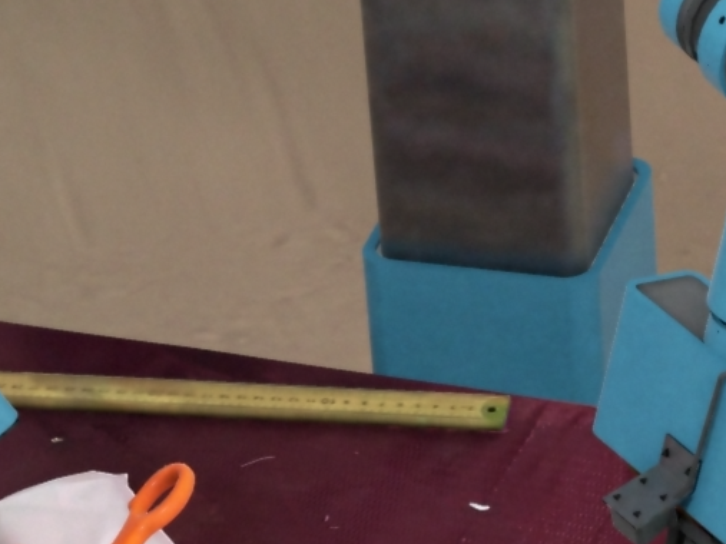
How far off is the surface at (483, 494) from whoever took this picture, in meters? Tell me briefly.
The camera is 3.13 m from the surface at (483, 494).
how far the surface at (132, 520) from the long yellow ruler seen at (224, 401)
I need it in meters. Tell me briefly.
Around 0.33 m.
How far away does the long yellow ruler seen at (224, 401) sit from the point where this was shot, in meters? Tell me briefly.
Estimated at 3.22 m.
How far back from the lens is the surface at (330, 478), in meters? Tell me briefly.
Depth: 3.16 m.
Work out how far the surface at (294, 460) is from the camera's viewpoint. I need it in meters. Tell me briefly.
About 3.17 m.
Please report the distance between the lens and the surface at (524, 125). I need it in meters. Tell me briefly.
It's roughly 3.25 m from the lens.
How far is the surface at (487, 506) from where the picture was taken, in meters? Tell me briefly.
Estimated at 3.12 m.
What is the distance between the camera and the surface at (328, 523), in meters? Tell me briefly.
3.12 m or so.
